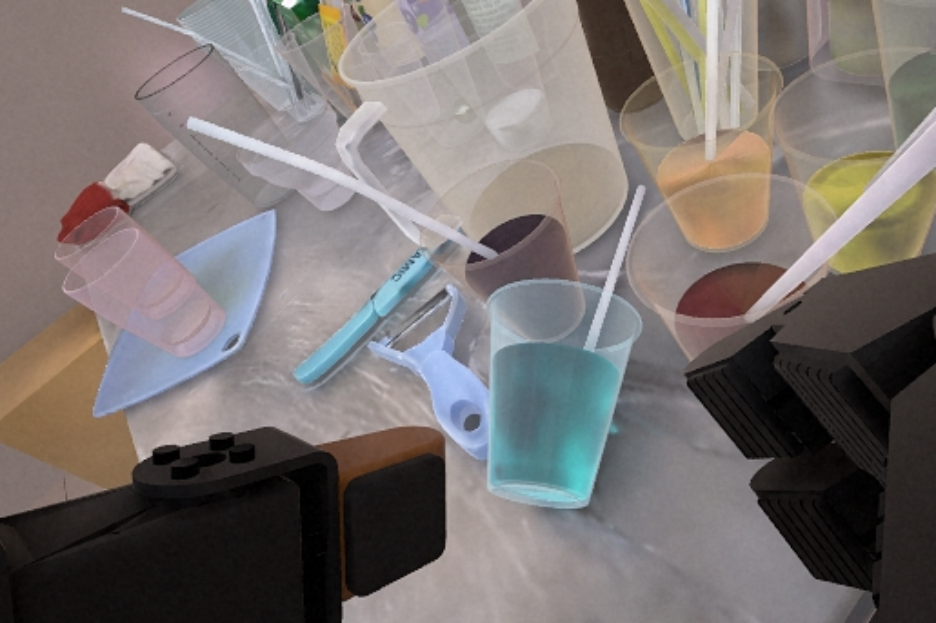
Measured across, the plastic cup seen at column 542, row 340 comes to 5.7 centimetres.
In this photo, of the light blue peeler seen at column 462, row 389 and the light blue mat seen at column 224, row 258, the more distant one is the light blue mat.
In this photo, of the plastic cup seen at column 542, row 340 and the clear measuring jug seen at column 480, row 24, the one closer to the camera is the plastic cup.
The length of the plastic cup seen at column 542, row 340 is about 9.9 centimetres.
